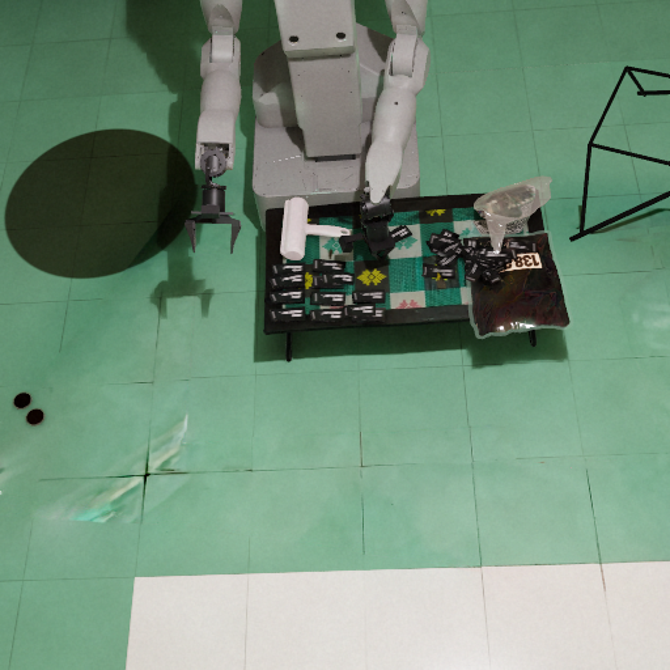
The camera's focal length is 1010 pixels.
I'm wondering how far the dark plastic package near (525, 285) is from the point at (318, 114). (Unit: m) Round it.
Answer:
0.8 meters.
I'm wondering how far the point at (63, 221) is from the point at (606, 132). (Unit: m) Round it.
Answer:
1.8 meters.
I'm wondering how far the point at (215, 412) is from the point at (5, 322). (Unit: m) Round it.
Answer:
0.8 meters.
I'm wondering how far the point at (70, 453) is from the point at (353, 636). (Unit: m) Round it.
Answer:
1.0 meters.
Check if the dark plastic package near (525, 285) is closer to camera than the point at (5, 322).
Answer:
Yes.
